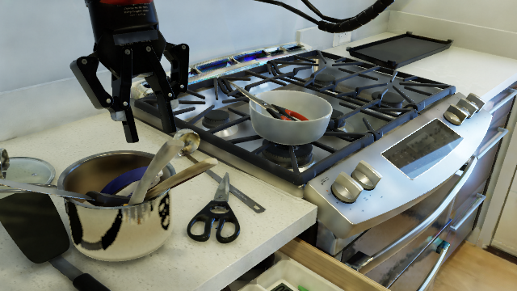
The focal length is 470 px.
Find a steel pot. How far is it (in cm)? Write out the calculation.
Position in the image: (88, 222)
Edges: (70, 229), (172, 222)
Apparent size = sqrt((172 - 70)^2 + (229 - 222)^2) = 102 px
True size: about 14.9 cm
Depth = focal length * true size / apparent size = 470 * 14.9 / 102 = 68.7 cm
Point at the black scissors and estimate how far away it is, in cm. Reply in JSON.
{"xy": [208, 216], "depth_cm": 79.4}
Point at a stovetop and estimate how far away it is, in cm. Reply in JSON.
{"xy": [217, 142], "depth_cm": 98.2}
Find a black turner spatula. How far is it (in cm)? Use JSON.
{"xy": [52, 238], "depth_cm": 70.6}
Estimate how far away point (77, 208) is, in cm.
65.6
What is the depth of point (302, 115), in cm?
103.7
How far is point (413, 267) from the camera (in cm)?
135.1
